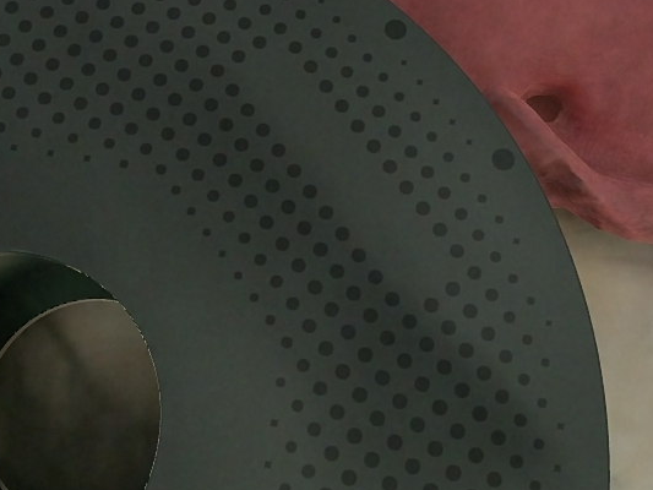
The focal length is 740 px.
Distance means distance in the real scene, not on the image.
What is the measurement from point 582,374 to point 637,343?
0.264 feet

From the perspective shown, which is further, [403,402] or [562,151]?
[562,151]

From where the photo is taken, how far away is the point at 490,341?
123 mm

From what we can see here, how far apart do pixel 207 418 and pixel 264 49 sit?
2.56 inches

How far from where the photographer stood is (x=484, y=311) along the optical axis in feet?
0.407

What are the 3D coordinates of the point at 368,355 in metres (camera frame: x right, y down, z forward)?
(0.007, 0.018, 0.122)

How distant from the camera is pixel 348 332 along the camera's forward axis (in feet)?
0.401

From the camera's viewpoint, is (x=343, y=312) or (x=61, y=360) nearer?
(x=343, y=312)

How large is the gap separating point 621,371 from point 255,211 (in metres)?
0.116

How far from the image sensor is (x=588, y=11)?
17.6cm

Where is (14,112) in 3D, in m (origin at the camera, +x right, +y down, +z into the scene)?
(-0.055, -0.023, 0.127)

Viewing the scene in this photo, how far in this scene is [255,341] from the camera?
12.1 centimetres

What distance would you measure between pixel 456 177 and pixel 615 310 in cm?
8.9

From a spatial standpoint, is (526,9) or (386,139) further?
(526,9)

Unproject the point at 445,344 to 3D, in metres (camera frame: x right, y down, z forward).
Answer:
(0.020, 0.016, 0.123)

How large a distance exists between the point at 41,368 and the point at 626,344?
150mm

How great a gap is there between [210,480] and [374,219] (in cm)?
5.1

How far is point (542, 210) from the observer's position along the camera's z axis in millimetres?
128

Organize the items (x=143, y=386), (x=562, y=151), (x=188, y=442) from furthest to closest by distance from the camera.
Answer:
(x=143, y=386)
(x=562, y=151)
(x=188, y=442)

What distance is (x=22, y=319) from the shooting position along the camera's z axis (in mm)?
182

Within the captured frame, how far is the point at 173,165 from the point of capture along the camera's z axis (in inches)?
4.97

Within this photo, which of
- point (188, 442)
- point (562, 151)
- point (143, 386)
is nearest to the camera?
point (188, 442)

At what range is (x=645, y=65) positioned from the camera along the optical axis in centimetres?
18.0
